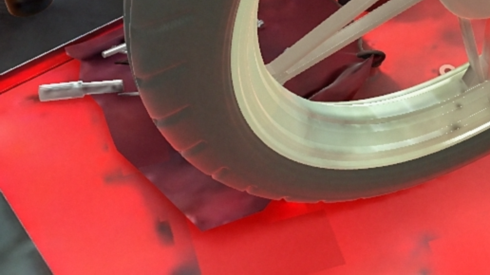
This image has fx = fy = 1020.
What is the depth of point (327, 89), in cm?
103.9
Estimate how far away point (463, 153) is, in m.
0.96
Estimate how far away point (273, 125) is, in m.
0.80
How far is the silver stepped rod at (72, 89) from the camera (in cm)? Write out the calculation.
Actual size: about 8.7 cm
Opposite edges: (39, 93), (123, 84)
Size in pixels = sqrt((123 - 39)^2 + (93 - 84)^2) = 84 px
Depth = focal length * actual size / size in pixels = 1020 * 8.7 / 84 = 105.6 cm
